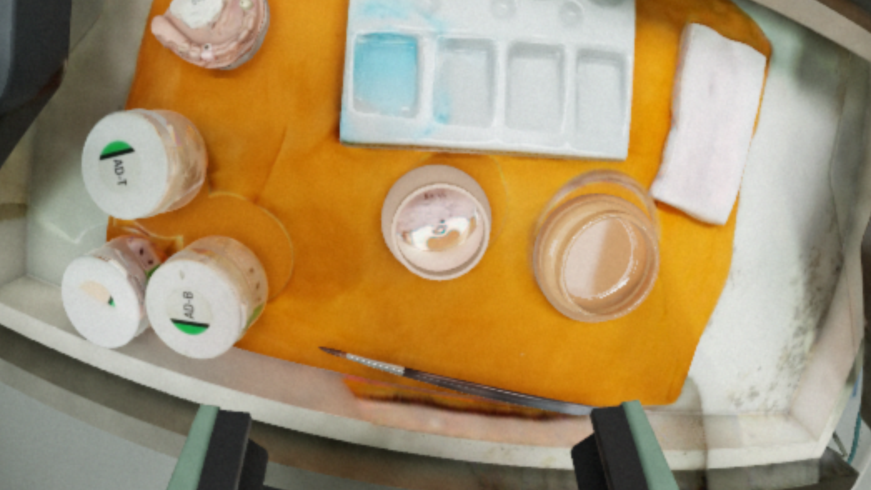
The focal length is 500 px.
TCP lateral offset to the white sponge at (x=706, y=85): Right by 0.19 m
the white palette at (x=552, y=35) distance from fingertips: 0.21 m
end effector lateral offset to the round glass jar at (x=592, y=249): Right by 0.11 m
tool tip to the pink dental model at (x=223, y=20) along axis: 0.19 m
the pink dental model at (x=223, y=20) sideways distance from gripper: Left by 0.10 m
